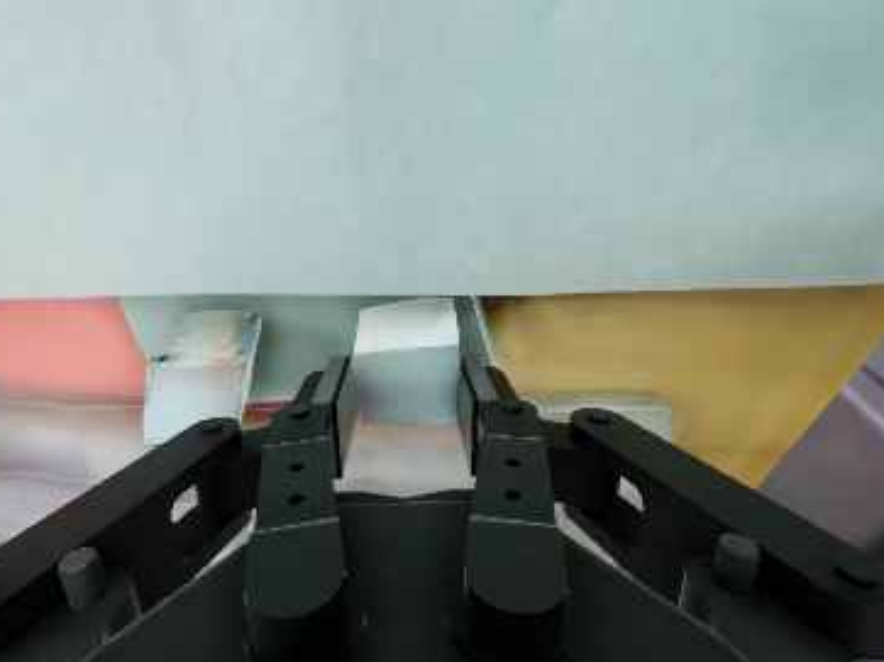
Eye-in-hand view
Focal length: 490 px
What's the depth of the white foam cube at (426, 355) in this frame, in centimeters? Just the number.
Answer: 14.0
What's the actual width across the white foam cube at (426, 355), in centimeters? Just the number.
Answer: 3.1
